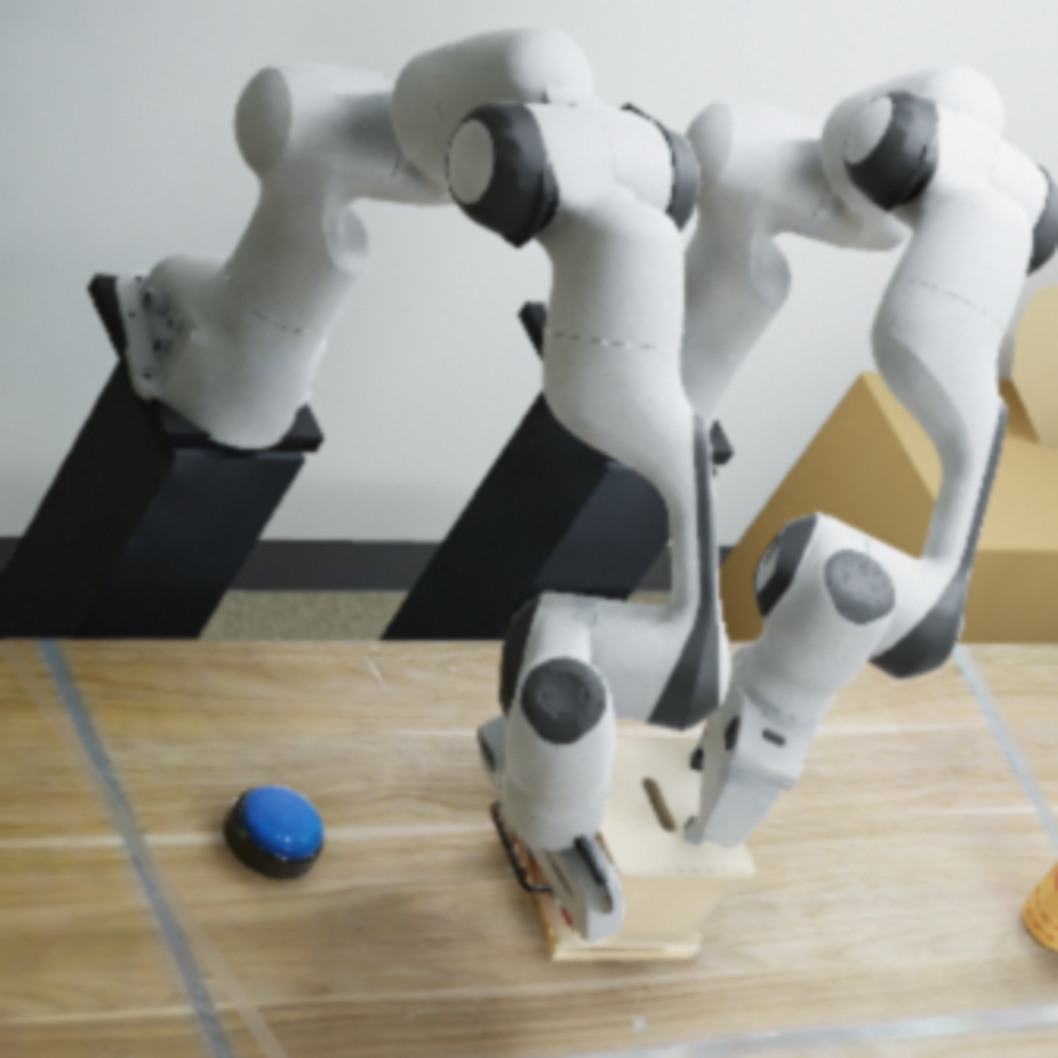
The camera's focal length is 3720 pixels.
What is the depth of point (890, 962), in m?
3.49
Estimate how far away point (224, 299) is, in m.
3.39
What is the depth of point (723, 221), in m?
3.58
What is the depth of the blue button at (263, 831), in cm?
312.5
